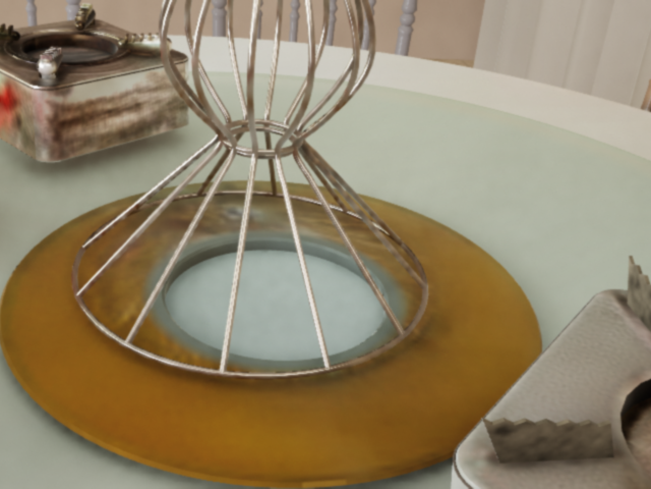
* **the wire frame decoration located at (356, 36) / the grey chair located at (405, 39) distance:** 103.7 centimeters.
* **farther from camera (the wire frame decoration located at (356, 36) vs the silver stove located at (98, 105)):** The silver stove.
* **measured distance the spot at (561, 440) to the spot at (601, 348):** 8.2 centimeters.
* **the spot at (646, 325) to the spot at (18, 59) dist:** 60.3 centimeters.
